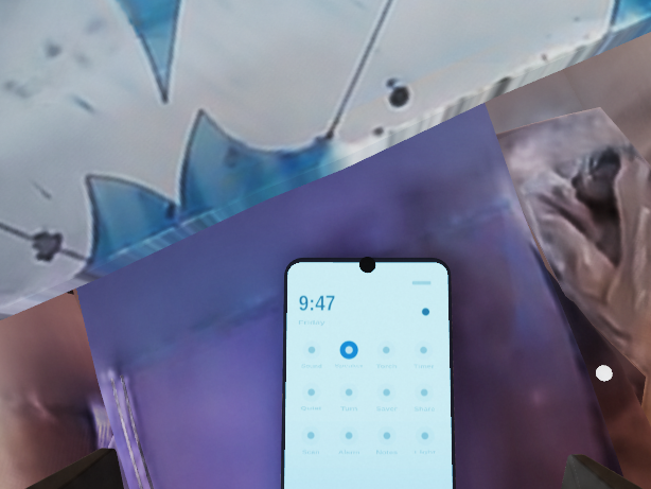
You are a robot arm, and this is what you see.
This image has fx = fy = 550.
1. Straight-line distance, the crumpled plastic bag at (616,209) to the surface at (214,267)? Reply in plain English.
roughly 0.189 m
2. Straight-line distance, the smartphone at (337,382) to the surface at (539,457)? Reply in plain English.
roughly 0.095 m
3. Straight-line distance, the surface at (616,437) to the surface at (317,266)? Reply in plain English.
roughly 0.167 m
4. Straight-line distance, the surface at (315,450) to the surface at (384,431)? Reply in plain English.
roughly 0.029 m
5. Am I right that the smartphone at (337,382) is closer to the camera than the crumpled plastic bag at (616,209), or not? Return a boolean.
True
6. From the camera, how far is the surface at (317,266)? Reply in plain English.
I'd say 0.237 m.
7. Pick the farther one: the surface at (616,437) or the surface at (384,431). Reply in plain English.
Looks like the surface at (616,437).
